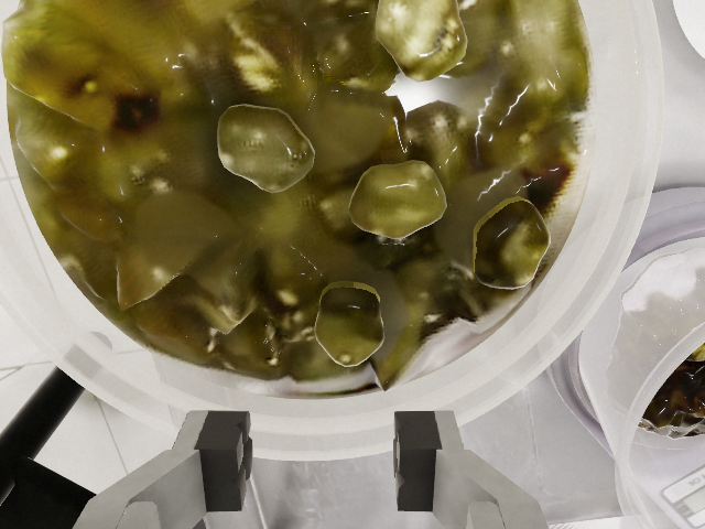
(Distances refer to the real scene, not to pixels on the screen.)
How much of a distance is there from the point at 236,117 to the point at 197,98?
1.6 centimetres

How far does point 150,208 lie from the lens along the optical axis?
0.609 feet

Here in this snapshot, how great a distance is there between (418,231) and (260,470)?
28.0 cm

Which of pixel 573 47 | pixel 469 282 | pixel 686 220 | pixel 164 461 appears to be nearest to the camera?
pixel 164 461

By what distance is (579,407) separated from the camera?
349 millimetres

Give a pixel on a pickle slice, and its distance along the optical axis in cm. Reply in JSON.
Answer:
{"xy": [355, 341], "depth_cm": 19.2}

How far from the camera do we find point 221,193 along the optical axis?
184mm

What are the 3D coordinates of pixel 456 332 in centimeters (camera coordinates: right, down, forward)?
(3.6, 2.3, 20.2)

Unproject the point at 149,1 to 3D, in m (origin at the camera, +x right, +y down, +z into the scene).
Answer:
(-0.057, -0.074, 0.163)

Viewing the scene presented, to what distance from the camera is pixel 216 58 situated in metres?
0.169

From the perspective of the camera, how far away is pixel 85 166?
0.178m

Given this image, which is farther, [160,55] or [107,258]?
[107,258]

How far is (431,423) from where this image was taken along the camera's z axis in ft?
0.451

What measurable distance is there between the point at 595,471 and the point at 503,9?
35.0cm

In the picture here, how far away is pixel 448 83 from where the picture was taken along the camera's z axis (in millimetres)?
172

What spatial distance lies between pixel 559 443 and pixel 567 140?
28.4cm

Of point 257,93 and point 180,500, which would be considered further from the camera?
point 257,93

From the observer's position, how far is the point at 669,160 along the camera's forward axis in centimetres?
32.9
